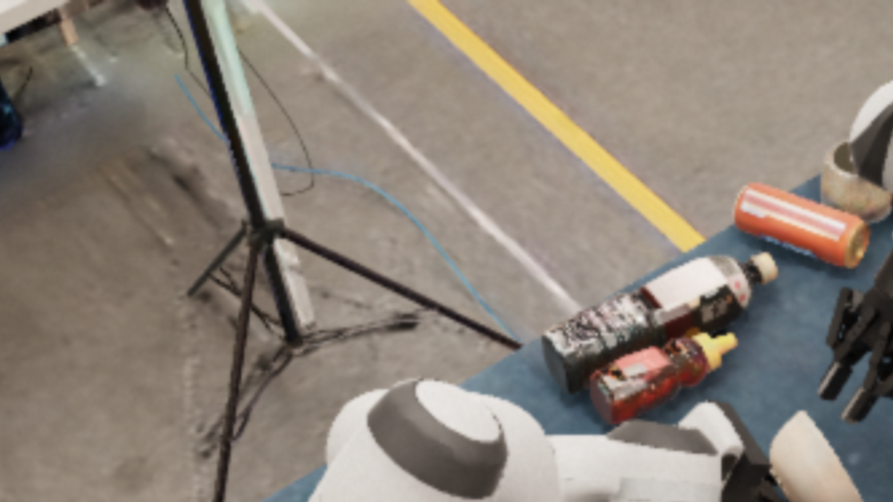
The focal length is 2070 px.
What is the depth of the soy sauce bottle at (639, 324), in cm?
225.7
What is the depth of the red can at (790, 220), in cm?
229.3
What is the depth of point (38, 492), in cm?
313.2
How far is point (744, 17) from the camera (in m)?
3.746
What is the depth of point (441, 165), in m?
3.547
